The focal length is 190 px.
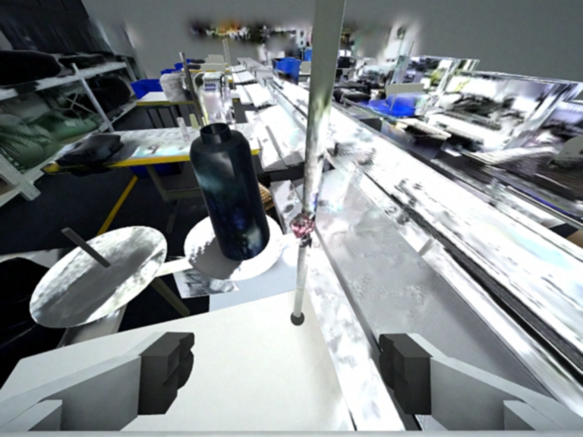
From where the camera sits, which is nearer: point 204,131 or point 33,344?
point 204,131

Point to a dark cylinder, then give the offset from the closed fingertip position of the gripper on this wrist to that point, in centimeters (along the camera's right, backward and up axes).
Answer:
[243, 202], offset (-4.3, -9.6, 7.0)

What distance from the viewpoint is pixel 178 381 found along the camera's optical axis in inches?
2.68

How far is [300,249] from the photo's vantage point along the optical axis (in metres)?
0.318

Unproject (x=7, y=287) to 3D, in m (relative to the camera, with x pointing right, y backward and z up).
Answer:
(-0.905, -0.599, -0.219)

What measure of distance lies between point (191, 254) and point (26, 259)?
3.182ft

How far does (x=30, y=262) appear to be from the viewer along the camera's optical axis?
69.3 cm

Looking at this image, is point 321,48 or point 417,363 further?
point 321,48

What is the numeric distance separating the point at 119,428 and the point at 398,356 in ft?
0.289

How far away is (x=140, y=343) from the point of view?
6.6 cm

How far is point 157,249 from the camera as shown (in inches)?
9.27

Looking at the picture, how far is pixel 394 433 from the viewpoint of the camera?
0.099ft

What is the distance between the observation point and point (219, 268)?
8.59 inches

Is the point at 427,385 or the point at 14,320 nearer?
the point at 427,385

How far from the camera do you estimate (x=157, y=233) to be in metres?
0.254

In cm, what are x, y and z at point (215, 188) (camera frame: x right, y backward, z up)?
(-6.4, -15.8, 2.5)

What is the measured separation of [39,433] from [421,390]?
9.0cm

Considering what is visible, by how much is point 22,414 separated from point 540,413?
11.0 centimetres
